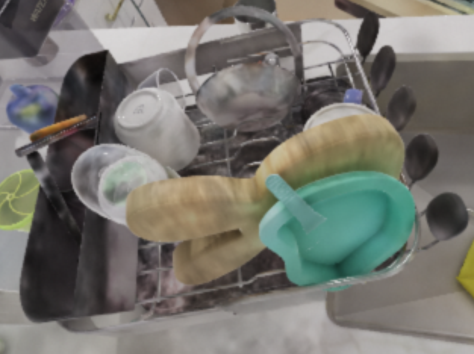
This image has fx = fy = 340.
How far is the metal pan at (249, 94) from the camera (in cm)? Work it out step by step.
Real span ≈ 12.9 cm
Edge pixels: (197, 106), (300, 83)
Apparent span = √((300 - 197)² + (106 - 83)²) = 106 px
Depth = focal length · real span / apparent span = 340 · 12.9 / 106 = 41.4 cm
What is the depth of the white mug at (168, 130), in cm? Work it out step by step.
Real span ≈ 11.0 cm
Edge pixels: (120, 104), (199, 147)
Apparent span = √((199 - 120)² + (147 - 104)²) = 90 px
Depth = focal length · real span / apparent span = 340 · 11.0 / 90 = 41.6 cm
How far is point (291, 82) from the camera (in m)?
0.402
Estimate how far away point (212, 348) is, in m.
0.394
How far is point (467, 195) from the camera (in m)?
0.659
